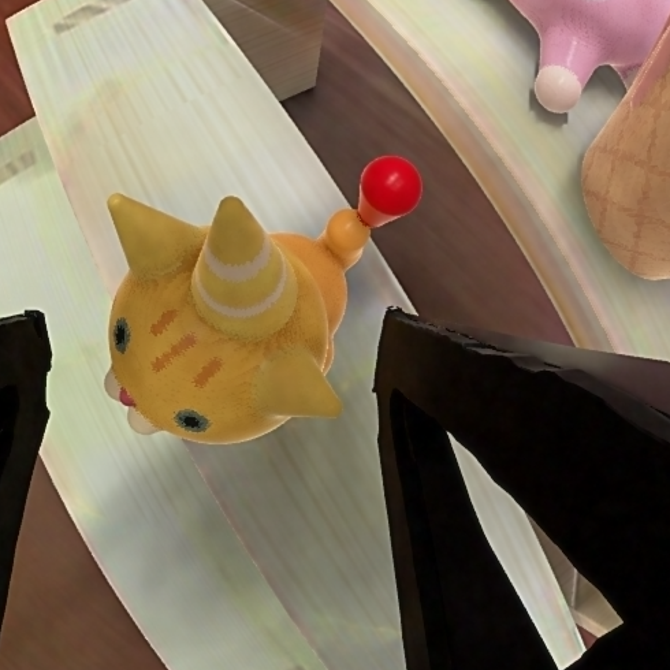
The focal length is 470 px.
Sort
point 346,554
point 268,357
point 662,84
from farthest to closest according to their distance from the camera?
1. point 346,554
2. point 268,357
3. point 662,84

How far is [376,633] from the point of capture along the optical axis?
105 millimetres

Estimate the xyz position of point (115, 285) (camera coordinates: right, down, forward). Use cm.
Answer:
(-5.4, -1.2, 10.7)

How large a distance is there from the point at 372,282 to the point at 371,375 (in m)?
0.023

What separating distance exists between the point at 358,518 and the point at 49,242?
15.5cm

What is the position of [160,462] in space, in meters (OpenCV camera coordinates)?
(-0.062, 0.048, 0.159)

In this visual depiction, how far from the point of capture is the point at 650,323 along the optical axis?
60 millimetres

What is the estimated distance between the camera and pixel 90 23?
0.115 m

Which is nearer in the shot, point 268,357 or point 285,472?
point 268,357

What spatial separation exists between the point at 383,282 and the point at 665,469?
0.327ft

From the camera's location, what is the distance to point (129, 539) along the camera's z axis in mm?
153

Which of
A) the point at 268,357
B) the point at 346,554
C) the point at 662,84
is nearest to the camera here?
the point at 662,84

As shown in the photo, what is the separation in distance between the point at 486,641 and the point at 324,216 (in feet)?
0.326

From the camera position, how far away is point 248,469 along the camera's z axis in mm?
106

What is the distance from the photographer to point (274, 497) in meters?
0.106

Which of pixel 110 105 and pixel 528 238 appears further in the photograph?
pixel 110 105

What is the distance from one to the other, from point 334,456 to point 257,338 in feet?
0.198

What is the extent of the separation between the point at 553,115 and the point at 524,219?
0.018 meters

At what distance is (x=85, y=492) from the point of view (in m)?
0.153

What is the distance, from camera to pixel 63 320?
0.159 metres

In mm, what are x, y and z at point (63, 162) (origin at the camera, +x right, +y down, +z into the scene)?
(-75, -47, 108)

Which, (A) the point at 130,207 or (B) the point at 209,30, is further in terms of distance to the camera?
(B) the point at 209,30

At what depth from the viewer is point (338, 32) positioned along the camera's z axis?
24.9cm
